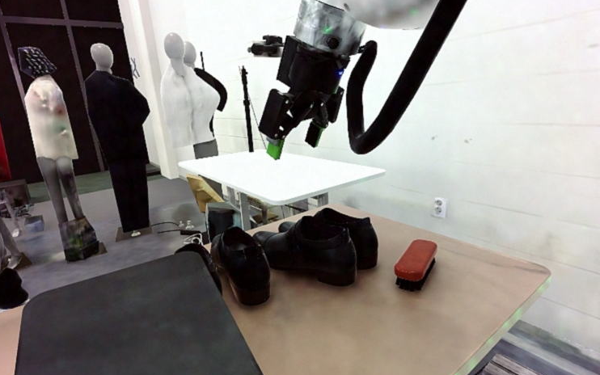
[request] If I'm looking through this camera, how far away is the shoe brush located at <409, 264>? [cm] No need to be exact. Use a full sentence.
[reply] Seen from the camera, the shoe brush located at <409, 264> lies at a depth of 58 cm.
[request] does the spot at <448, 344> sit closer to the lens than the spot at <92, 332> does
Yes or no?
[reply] no
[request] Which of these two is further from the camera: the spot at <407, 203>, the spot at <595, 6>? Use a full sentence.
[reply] As for the spot at <407, 203> and the spot at <595, 6>, the farther away is the spot at <407, 203>.
